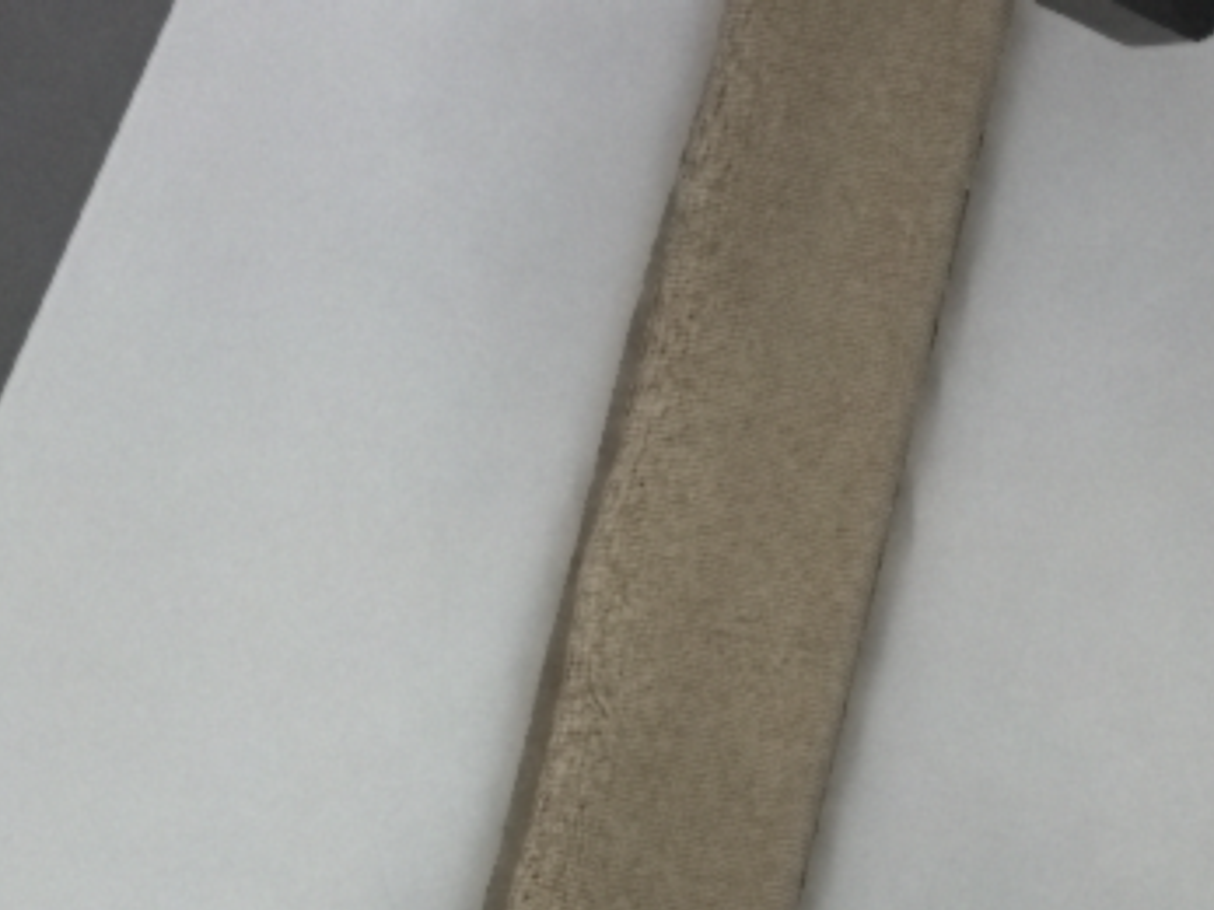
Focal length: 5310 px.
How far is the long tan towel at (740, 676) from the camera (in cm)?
156.7
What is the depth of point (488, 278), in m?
1.595
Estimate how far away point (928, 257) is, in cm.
157.4
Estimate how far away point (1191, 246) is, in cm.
158.4
